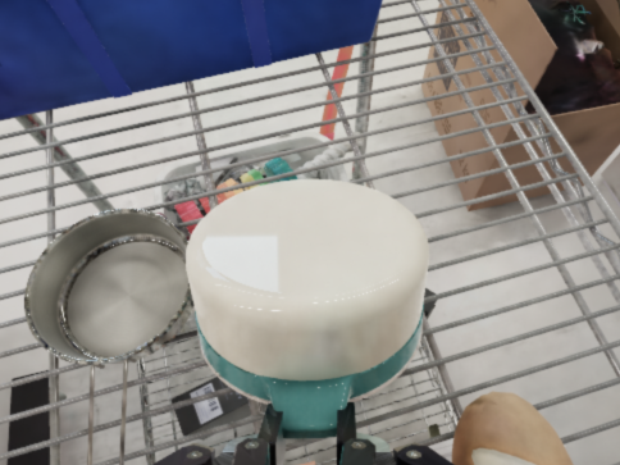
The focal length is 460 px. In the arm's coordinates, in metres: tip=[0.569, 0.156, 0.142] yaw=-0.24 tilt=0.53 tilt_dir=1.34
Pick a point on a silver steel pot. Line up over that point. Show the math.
Silver steel pot: at (82, 311)
Spot straight below the gripper: (316, 435)
Error right in the image ≈ -0.150 m
Error up in the image ≈ 0.072 m
Image right, in the arm's axes = (cos(yaw), sin(yaw)) = (cos(-0.24), sin(-0.24)) = (0.971, -0.238)
Image up, in the arm's axes = (-sin(yaw), cos(yaw)) = (0.238, 0.971)
Move = error right * image right + error up * image up = -0.150 * (0.971, -0.238) + 0.072 * (0.238, 0.971) = (-0.129, 0.106) m
Goal = tip + move = (0.569, 0.156) + (-0.129, 0.106) = (0.440, 0.262) m
Distance to move = sqrt((-0.129)^2 + 0.106^2) = 0.167 m
Lined up before the move (within 0.02 m)? 0.167 >= 0.02, so no
